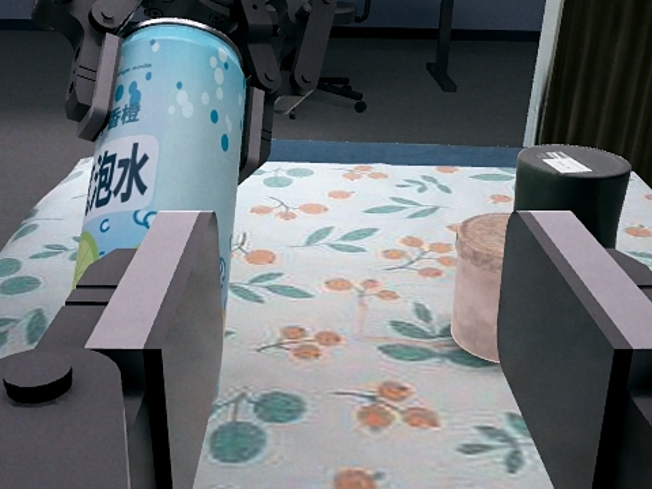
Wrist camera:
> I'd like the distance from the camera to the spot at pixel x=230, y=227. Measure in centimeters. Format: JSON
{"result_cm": 30.4}
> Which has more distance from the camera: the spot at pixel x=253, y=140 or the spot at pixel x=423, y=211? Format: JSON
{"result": "spot at pixel x=423, y=211"}
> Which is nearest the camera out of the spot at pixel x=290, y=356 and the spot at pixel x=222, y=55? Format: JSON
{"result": "spot at pixel x=222, y=55"}
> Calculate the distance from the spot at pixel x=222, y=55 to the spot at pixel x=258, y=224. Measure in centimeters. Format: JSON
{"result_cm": 42.2}
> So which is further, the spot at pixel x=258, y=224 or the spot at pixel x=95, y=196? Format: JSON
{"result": "spot at pixel x=258, y=224"}
